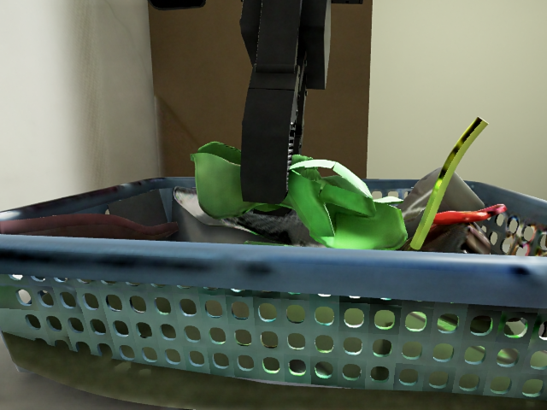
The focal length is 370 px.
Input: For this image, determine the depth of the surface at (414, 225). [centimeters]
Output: about 23.3cm
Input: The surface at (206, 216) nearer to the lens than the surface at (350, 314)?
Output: no
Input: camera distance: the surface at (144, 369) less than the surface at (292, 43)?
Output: yes
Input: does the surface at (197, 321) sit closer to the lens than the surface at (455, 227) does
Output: yes
